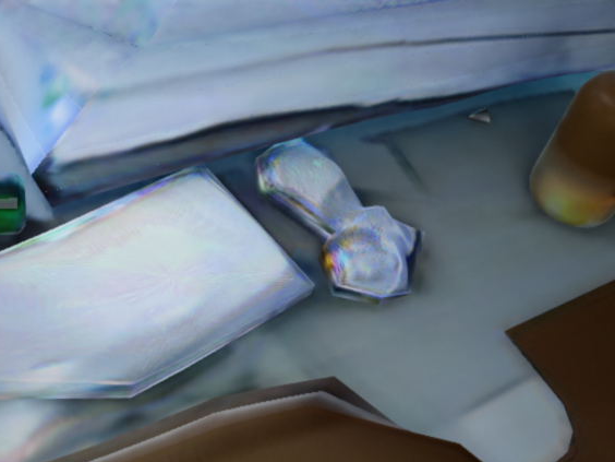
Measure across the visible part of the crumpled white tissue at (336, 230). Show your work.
Real span ≈ 13.6 cm
Opposite edges: (254, 166), (410, 288)
Span in pixels = √((410 - 254)² + (288 - 166)²) = 198 px
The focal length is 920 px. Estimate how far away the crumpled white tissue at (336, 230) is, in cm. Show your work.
Distance from the camera = focal length × real span / span in pixels = 920 × 13.6 / 198 = 63.2 cm
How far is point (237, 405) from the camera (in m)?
0.47
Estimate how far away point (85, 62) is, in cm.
53.9
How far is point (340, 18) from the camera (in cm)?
60.4
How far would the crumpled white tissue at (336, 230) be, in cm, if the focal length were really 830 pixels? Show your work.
Distance from the camera = focal length × real span / span in pixels = 830 × 13.6 / 198 = 57.0 cm
